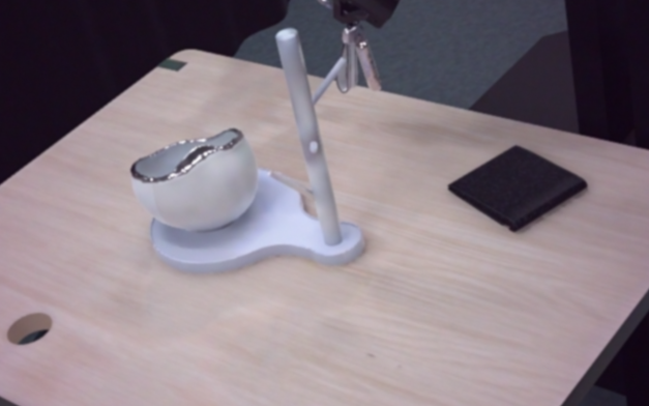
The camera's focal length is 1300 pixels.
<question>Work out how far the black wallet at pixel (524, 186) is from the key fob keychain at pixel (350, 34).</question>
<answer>0.8 feet</answer>
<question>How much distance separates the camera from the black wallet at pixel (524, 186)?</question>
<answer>4.4 feet</answer>
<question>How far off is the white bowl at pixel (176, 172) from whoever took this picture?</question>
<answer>4.4 feet</answer>
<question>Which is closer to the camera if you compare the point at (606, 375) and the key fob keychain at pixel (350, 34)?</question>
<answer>the key fob keychain at pixel (350, 34)</answer>
